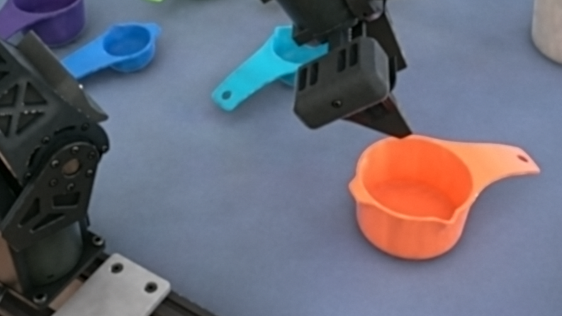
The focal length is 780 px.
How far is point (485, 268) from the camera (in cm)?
56.3
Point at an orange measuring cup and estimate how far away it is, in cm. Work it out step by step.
Location: (423, 190)
Endpoints: (365, 235), (472, 144)
Span in the image = √((472 − 365)² + (235 − 144)²) = 140 px
Actual span ≈ 10.8 cm
Distance = focal length × actual span ÷ span in the image = 780 × 10.8 ÷ 140 = 60.2 cm
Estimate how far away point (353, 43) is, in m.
0.48
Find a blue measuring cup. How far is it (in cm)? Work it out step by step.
Location: (122, 55)
Endpoints: (69, 55), (154, 43)
Span in the image = √((154 − 69)² + (55 − 43)²) = 86 px
Actual span ≈ 8.2 cm
Distance = focal length × actual span ÷ span in the image = 780 × 8.2 ÷ 86 = 74.4 cm
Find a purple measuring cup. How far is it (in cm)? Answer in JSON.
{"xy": [39, 10], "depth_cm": 82.5}
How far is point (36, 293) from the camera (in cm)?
49.8
